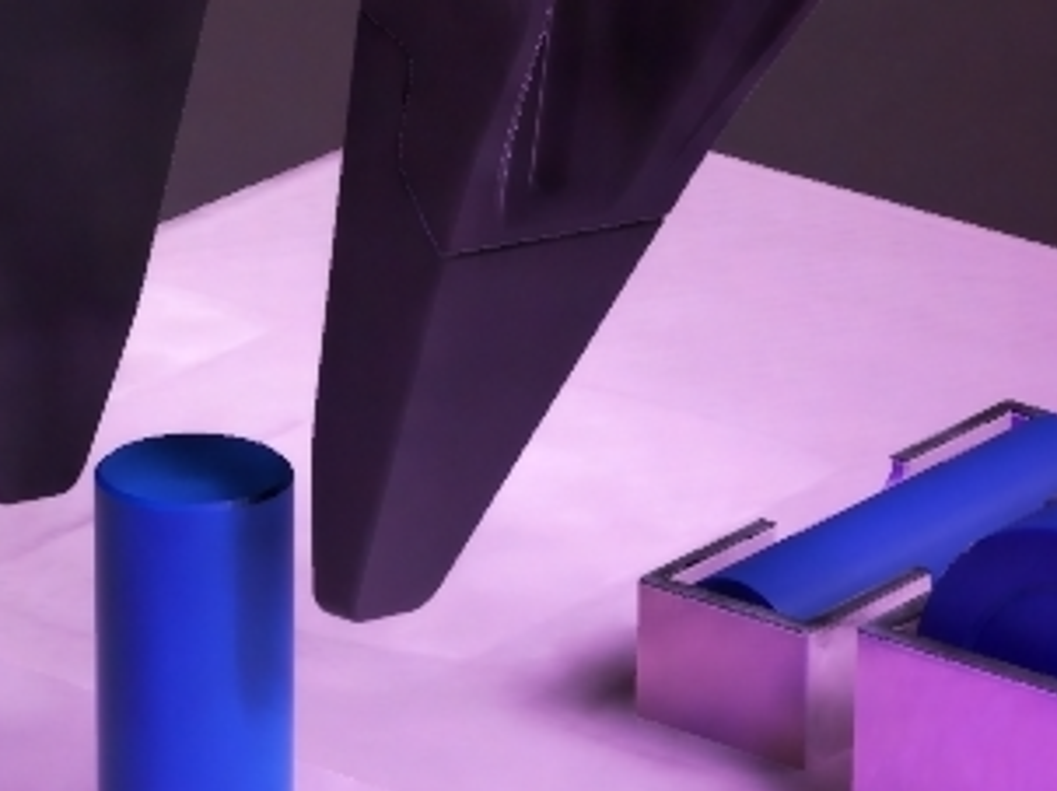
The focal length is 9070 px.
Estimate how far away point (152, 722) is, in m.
0.717
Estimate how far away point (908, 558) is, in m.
0.793
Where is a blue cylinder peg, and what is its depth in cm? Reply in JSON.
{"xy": [169, 722], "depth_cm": 71.6}
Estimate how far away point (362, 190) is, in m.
0.685
